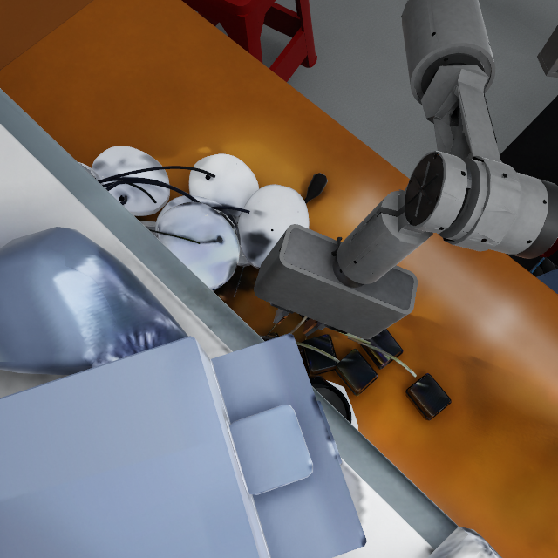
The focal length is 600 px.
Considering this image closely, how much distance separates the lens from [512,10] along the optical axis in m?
2.034

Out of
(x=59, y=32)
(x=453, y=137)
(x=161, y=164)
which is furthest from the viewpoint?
(x=59, y=32)

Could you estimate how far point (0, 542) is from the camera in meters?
0.277

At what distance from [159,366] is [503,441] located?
2.218 ft

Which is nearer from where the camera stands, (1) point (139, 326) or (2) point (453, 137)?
(1) point (139, 326)

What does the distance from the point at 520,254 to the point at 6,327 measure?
0.364 meters

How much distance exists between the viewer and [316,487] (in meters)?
0.337

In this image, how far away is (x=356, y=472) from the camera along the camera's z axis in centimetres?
42.6

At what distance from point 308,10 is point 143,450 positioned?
172.8 cm

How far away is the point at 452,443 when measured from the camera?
0.836 metres

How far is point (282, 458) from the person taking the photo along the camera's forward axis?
0.328 metres

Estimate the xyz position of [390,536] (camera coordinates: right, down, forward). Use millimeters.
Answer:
(74, 171, 396)

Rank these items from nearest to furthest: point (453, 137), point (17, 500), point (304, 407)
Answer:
point (17, 500)
point (304, 407)
point (453, 137)

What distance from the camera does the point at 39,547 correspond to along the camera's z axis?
276 mm

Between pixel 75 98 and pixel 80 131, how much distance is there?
0.229ft

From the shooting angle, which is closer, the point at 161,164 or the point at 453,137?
the point at 453,137

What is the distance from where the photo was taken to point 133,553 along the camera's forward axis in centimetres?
27.4

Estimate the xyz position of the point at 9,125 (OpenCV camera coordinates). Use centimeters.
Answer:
(-24.4, -13.9, 53.9)

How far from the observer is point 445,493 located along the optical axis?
81.4cm

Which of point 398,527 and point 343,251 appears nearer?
point 398,527

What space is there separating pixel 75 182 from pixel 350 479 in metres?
0.333

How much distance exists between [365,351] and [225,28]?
107.5 centimetres

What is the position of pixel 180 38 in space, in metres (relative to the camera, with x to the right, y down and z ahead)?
(-0.181, -0.443, 1.099)
